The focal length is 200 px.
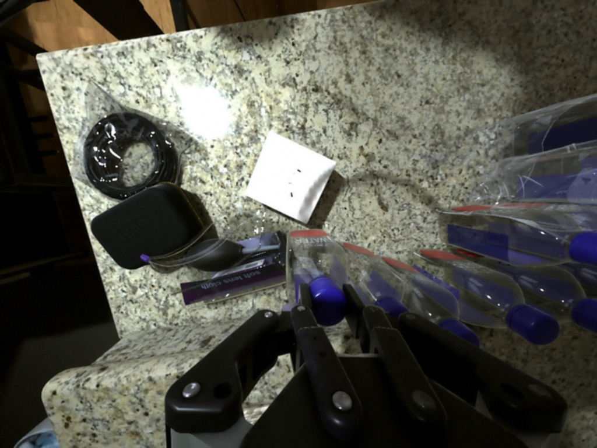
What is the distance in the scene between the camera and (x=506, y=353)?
25.7 centimetres

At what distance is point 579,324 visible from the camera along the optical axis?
0.20m

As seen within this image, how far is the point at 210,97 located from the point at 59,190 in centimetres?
131.2

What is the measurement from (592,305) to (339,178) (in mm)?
298

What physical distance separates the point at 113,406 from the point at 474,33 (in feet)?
2.42

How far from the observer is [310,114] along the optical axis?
324mm

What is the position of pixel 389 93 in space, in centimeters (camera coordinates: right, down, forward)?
(14.4, -20.7, 32.0)

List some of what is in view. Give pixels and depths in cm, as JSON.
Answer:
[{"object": "water bottle", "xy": [494, 240], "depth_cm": 24.6}, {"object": "purple packaging", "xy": [217, 265], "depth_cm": 27.3}, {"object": "black zippered case", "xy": [122, 228], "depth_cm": 28.5}, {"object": "small white box", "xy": [288, 171], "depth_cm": 29.1}]

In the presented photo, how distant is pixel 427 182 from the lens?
1.118 feet

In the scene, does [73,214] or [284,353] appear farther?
[73,214]

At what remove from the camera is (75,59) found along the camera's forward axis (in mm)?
309

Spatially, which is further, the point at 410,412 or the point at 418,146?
the point at 418,146

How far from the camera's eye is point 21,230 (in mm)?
1069

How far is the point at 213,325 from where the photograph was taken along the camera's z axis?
35.7cm

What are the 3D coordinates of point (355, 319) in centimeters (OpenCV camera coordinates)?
(3.6, 6.1, 12.8)

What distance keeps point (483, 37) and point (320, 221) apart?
0.38m

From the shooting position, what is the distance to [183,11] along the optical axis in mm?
339
